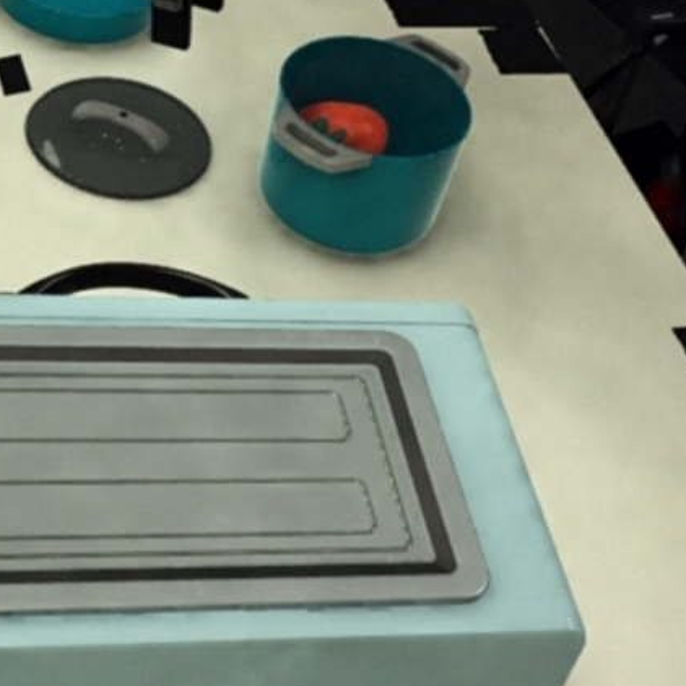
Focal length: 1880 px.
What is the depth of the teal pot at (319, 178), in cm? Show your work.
Physical span ≈ 10.9 cm
Edges: (269, 119), (456, 161)
Span in pixels = √((456 − 269)² + (161 − 119)²) = 192 px
Depth = focal length × physical span / span in pixels = 1880 × 10.9 / 192 = 106.7 cm
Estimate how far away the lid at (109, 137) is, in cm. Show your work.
Physical span ≈ 11.2 cm
Edges: (24, 123), (211, 154)
Span in pixels = √((211 − 24)² + (154 − 123)²) = 190 px
Depth = focal length × physical span / span in pixels = 1880 × 11.2 / 190 = 110.8 cm
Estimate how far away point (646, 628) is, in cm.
93.0
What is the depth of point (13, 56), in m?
1.17
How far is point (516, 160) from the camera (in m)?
1.19
